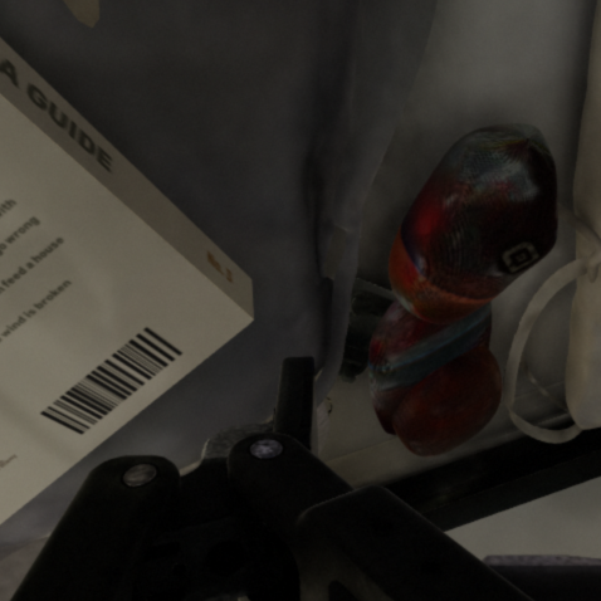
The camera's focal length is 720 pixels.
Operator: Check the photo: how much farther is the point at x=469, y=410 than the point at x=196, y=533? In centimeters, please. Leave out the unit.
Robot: 28.9
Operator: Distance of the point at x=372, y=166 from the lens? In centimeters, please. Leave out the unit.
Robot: 27.9
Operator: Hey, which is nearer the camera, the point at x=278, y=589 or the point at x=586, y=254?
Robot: point at x=278, y=589
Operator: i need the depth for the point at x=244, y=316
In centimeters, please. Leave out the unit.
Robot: 22.0
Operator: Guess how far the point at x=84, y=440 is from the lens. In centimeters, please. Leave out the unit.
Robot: 22.5
